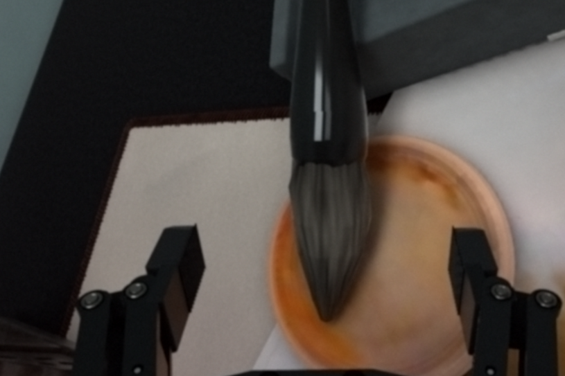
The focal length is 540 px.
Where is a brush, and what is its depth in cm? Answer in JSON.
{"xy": [319, 167], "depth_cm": 19.3}
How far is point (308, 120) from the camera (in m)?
0.191
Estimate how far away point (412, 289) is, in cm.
20.3
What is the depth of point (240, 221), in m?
0.267
